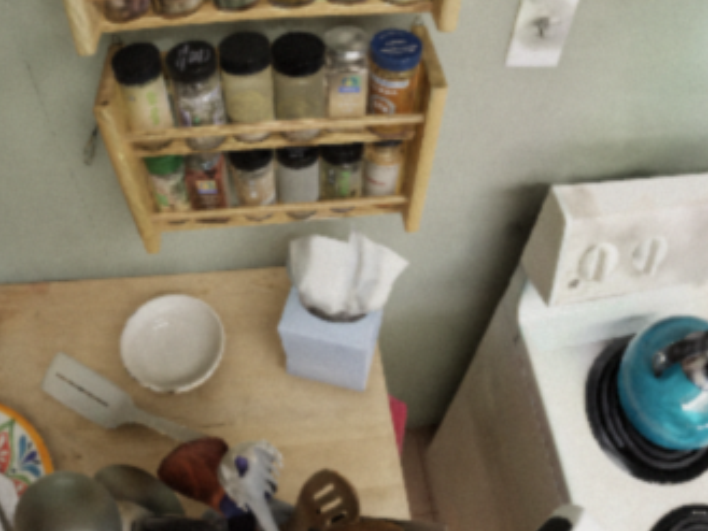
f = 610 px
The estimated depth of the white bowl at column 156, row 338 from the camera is 829 mm.
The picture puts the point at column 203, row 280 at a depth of 899 mm.
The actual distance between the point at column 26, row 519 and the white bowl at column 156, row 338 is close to 421 mm.
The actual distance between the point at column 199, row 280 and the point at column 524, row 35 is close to 578 mm.
